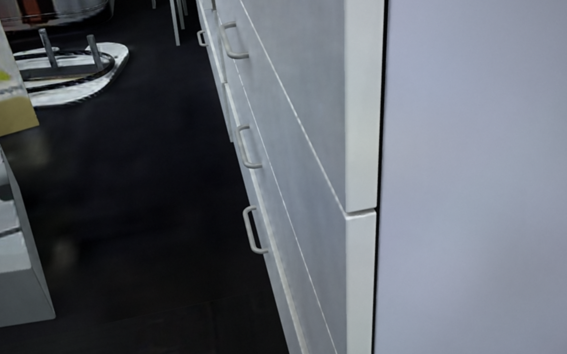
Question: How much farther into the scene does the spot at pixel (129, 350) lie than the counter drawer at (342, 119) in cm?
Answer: 65.2

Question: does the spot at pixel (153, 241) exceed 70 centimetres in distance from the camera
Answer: Yes.

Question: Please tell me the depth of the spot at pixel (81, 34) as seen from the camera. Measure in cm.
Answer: 215.7

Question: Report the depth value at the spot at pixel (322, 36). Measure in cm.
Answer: 25.2

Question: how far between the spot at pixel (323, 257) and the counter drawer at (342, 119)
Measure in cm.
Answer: 13.9

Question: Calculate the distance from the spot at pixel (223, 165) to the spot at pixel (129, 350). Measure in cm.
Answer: 53.0

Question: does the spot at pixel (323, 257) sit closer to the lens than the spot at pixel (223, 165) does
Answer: Yes.

